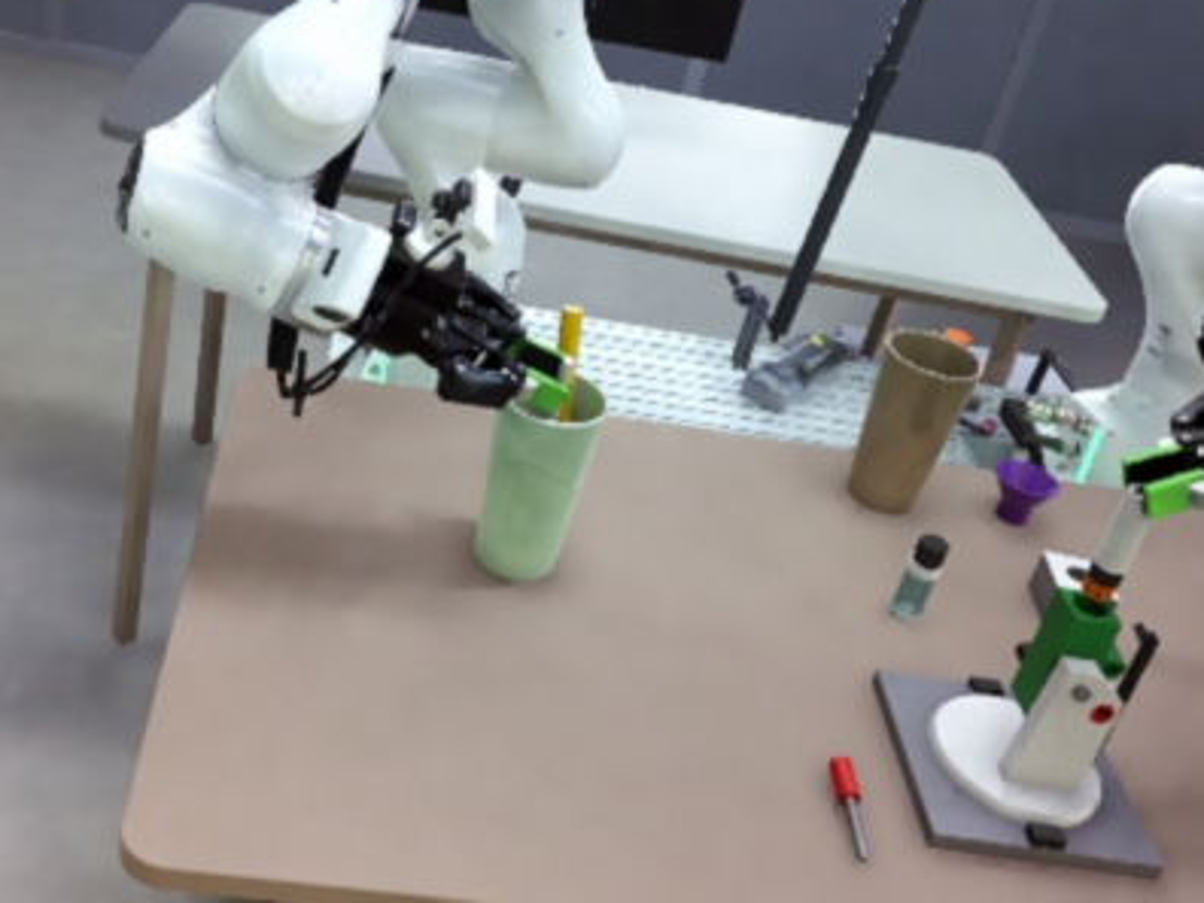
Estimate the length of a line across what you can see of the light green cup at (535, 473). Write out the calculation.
True size: about 7.7 cm
Edge pixels: (490, 457), (580, 489)
Size in pixels = sqrt((580 - 490)^2 + (489 - 457)^2) = 96 px
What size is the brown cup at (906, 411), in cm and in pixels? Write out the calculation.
True size: about 17.6 cm
Edge pixels: (860, 504), (944, 337)
Size in pixels = sqrt((944 - 860)^2 + (504 - 337)^2) = 187 px
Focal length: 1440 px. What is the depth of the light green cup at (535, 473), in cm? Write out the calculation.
Depth = focal length * true size / size in pixels = 1440 * 7.7 / 96 = 115.5 cm
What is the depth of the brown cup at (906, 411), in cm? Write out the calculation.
Depth = focal length * true size / size in pixels = 1440 * 17.6 / 187 = 135.5 cm
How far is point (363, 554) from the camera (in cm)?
117.3
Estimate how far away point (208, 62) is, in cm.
217.7
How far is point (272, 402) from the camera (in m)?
1.347
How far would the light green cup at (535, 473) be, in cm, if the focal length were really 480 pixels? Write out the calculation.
Depth = focal length * true size / size in pixels = 480 * 7.7 / 96 = 38.5 cm
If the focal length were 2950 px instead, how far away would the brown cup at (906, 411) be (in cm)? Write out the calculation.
Depth = focal length * true size / size in pixels = 2950 * 17.6 / 187 = 277.6 cm
